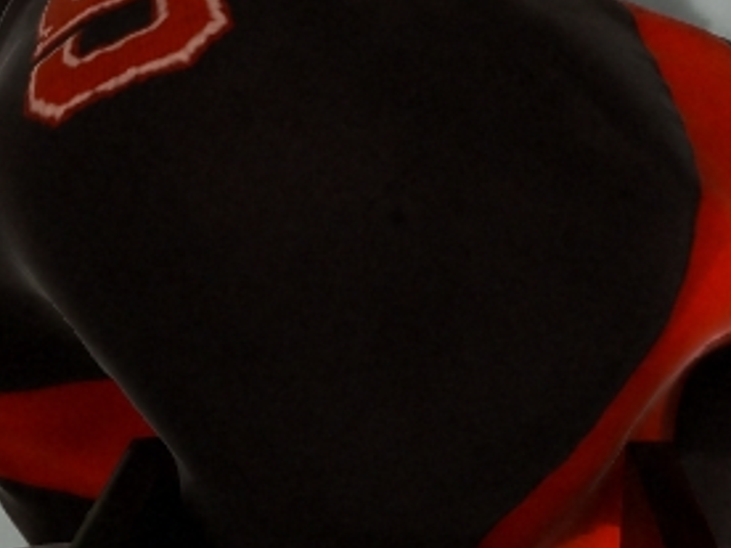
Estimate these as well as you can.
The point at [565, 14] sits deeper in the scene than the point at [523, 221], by 3.0 cm.
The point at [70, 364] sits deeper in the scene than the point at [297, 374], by 6.2 cm.
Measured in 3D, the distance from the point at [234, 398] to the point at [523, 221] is 4.3 cm.
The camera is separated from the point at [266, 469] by 13.5 cm.
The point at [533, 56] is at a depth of 14.5 cm.
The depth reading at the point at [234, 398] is 13.2 cm.
